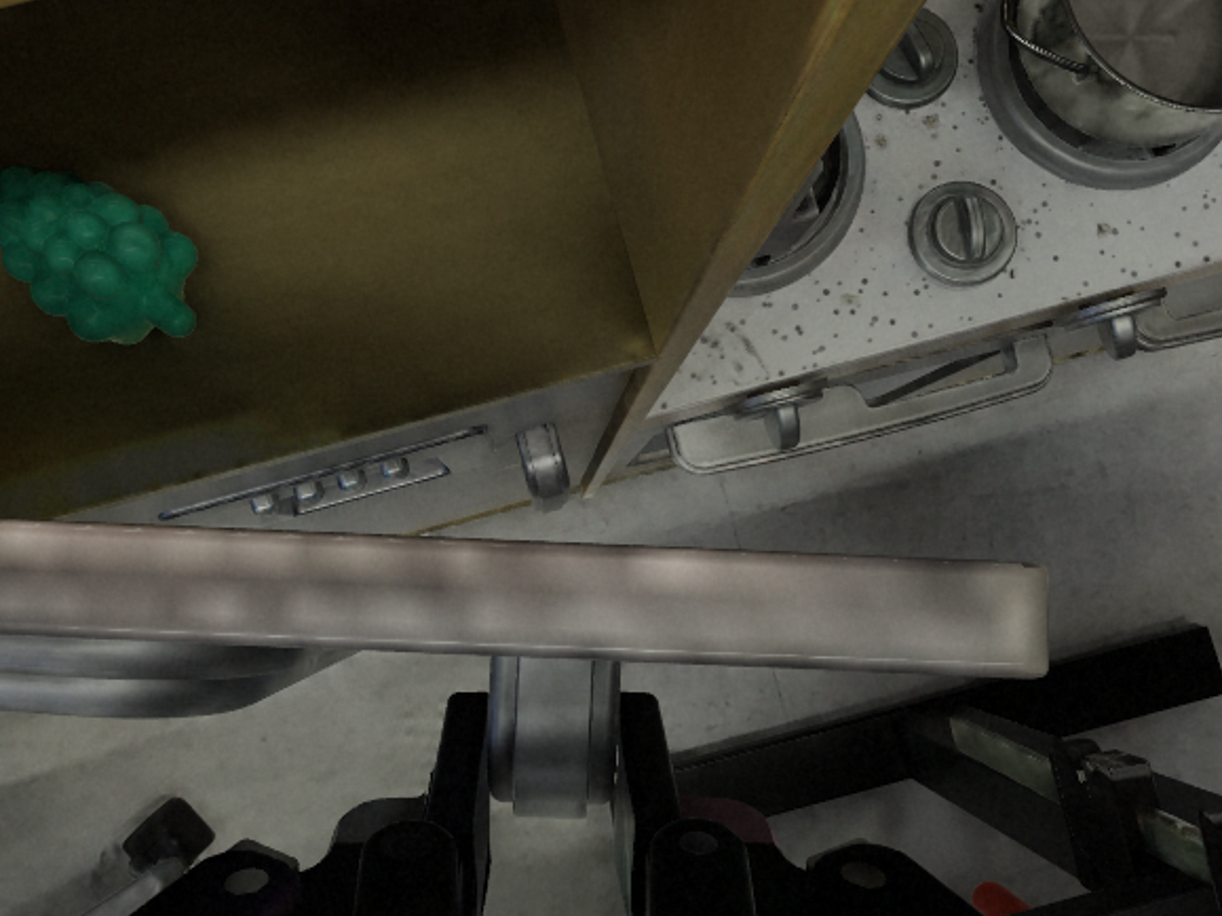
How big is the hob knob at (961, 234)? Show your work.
Physical span ≈ 3.5 cm
Edges: (941, 255), (991, 205)
Span in the image = sqrt((991 - 941)^2 + (255 - 205)^2) = 71 px
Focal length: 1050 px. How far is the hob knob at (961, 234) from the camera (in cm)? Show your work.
Depth = focal length * physical span / span in the image = 1050 * 3.5 / 71 = 51.8 cm
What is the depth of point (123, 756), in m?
1.047
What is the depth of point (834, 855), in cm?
12.6
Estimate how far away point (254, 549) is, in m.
0.081
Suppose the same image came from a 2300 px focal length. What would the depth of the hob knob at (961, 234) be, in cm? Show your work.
Depth = focal length * physical span / span in the image = 2300 * 3.5 / 71 = 113.4 cm
